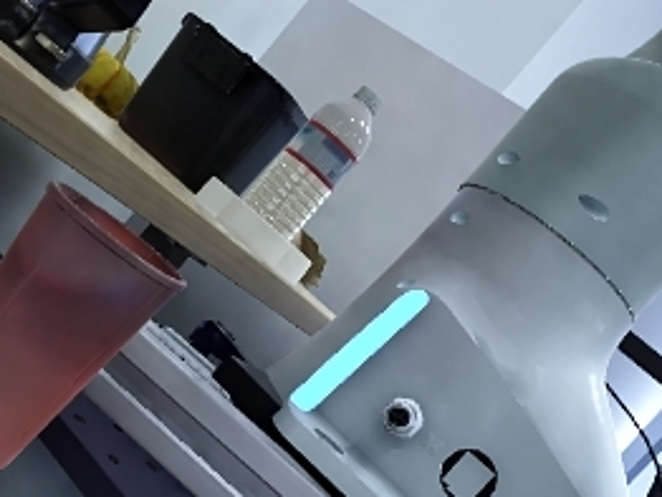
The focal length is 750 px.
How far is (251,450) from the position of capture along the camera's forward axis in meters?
0.301

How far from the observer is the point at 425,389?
0.321 m

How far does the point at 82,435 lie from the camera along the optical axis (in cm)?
28.2

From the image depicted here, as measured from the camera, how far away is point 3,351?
0.717 feet

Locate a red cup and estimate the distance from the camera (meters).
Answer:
(74,298), 0.219 meters

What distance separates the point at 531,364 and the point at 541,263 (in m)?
0.046

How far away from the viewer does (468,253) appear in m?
0.349

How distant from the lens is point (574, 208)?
0.340 m

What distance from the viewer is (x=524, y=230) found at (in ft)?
1.125

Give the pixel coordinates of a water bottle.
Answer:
[306, 177]

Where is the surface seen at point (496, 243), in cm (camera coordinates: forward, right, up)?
(34.5, 7.3, 0.0)

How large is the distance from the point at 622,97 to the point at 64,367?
262 mm

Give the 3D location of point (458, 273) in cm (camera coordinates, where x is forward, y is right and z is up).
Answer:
(34.5, 5.7, -1.4)

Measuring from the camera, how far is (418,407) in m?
0.318
